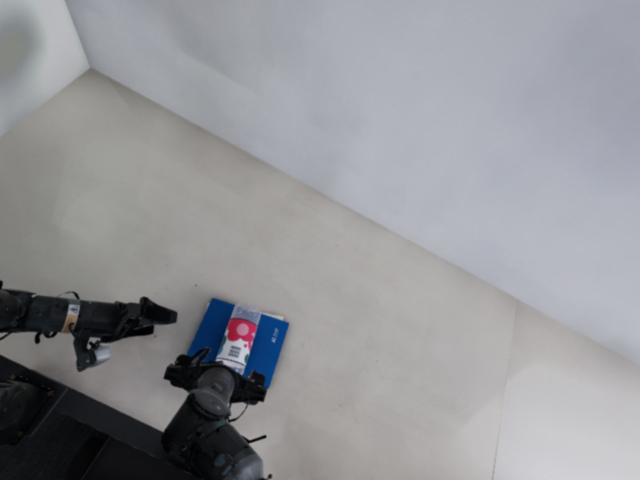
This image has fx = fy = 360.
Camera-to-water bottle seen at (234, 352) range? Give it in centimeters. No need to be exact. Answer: 73 centimetres
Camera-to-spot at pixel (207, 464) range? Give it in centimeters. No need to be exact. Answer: 39 centimetres
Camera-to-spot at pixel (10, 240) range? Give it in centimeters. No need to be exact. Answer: 80 centimetres
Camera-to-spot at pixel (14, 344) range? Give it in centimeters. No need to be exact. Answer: 72 centimetres
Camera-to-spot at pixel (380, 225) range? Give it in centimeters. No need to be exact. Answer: 105 centimetres
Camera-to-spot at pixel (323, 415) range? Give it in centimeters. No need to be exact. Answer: 79 centimetres
